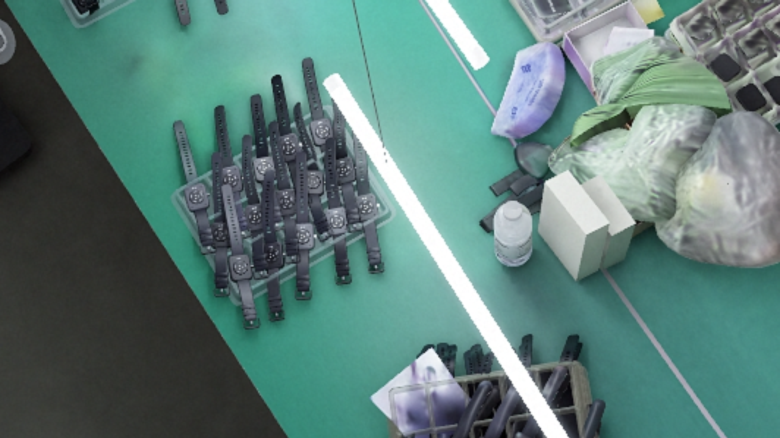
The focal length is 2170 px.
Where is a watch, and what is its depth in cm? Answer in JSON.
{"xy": [315, 177], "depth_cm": 358.5}
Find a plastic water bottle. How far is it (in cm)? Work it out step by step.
Position in the image: (516, 248)
Edges: (494, 235), (532, 235)
Size in pixels = 532 - 494 = 38 px
Physical size ~ 5.9 cm
Distance from the camera = focal length * physical size / size in pixels = 2170 * 5.9 / 38 = 336.9 cm
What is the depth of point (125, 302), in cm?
436.5
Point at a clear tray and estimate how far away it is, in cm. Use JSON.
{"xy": [186, 214], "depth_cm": 358.7}
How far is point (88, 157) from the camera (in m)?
4.464
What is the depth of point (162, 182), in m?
3.630
